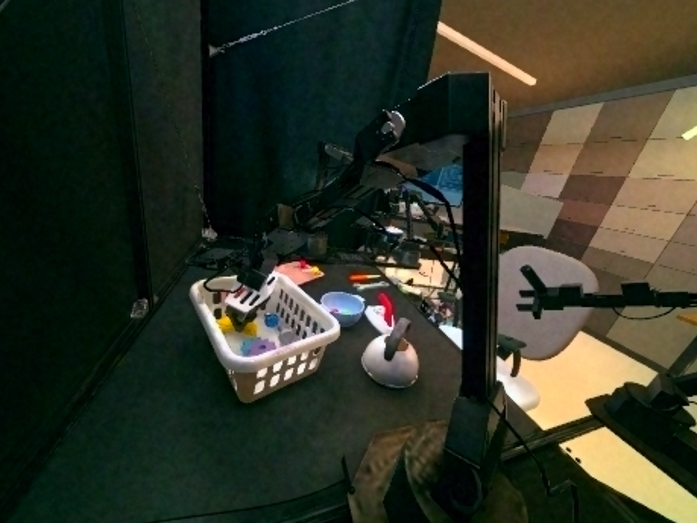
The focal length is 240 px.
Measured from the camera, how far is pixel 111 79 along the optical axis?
1.293 ft

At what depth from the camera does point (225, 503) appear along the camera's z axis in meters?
0.268

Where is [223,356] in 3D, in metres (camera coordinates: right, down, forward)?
(-0.166, 0.130, 0.328)

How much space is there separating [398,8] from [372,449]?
1445 millimetres

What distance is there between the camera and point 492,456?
200 mm

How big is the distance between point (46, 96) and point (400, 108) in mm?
396

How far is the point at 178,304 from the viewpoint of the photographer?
601 millimetres

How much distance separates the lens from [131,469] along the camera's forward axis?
0.288 m

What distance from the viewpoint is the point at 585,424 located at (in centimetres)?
43.2

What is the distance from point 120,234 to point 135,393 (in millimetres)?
271

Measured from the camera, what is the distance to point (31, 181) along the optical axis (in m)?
0.278

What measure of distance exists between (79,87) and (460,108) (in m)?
0.479

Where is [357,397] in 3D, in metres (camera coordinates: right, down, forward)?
(0.021, 0.253, 0.430)

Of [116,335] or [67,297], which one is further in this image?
[116,335]

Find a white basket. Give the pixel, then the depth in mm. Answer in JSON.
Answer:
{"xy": [278, 371], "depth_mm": 387}

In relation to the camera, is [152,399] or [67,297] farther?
[152,399]

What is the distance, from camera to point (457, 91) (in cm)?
16.2

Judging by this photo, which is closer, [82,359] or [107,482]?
[107,482]
